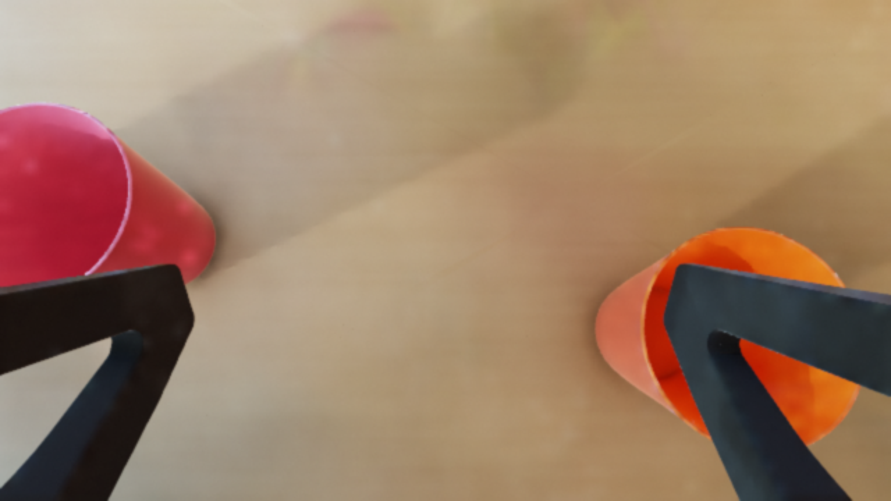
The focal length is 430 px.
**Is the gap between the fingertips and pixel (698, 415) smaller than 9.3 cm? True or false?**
False

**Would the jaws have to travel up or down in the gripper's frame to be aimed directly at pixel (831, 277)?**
Down

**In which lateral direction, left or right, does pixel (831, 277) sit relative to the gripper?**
Right

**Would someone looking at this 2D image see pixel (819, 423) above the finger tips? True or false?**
False

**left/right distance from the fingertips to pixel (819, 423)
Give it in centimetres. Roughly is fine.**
Right 13 cm

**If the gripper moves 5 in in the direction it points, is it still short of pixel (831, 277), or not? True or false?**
False

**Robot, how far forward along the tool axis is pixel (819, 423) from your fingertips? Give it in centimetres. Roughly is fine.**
3 cm

